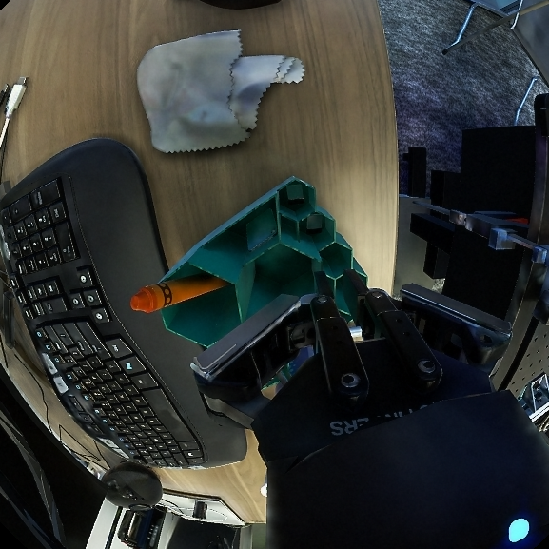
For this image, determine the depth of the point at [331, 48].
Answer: In this image, the depth of the point at [331, 48] is roughly 15 centimetres.
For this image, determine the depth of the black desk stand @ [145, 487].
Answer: In this image, the depth of the black desk stand @ [145, 487] is roughly 37 centimetres.
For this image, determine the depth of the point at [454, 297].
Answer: In this image, the depth of the point at [454, 297] is roughly 43 centimetres.
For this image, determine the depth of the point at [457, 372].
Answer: In this image, the depth of the point at [457, 372] is roughly 7 centimetres.
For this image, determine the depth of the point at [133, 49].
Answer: In this image, the depth of the point at [133, 49] is roughly 15 centimetres.
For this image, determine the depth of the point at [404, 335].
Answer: In this image, the depth of the point at [404, 335] is roughly 8 centimetres.
